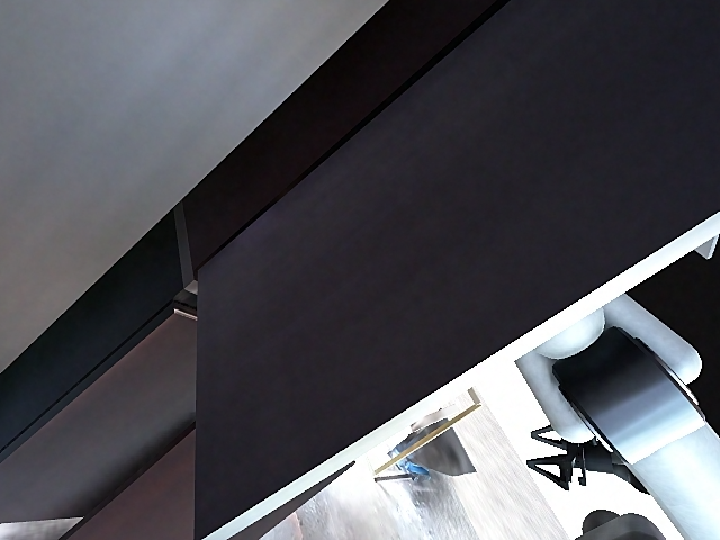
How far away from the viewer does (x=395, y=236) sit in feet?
0.928

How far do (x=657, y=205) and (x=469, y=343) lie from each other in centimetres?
11.1

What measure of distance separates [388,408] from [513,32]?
1.013 ft

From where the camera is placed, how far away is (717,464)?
0.284 metres

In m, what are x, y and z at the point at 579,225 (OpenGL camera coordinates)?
(0.114, 0.023, -0.207)

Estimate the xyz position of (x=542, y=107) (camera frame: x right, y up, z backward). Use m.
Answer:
(0.121, 0.108, -0.263)

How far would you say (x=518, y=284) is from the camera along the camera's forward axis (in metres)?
0.210

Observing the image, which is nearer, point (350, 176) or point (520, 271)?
point (520, 271)

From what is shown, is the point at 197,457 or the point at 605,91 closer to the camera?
the point at 605,91

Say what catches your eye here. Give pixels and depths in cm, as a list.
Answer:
- thin tan strip (446, 428): 188.1 cm

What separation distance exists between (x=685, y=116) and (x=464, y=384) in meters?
0.178

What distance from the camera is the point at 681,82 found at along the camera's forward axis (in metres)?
0.214

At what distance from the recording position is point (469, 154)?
11.05 inches

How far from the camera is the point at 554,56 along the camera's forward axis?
0.280 m

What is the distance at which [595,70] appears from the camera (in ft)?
0.828

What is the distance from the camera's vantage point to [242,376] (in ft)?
0.997

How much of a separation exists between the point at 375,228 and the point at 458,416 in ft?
5.881

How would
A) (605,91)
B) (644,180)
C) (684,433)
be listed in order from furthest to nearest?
(684,433) → (605,91) → (644,180)
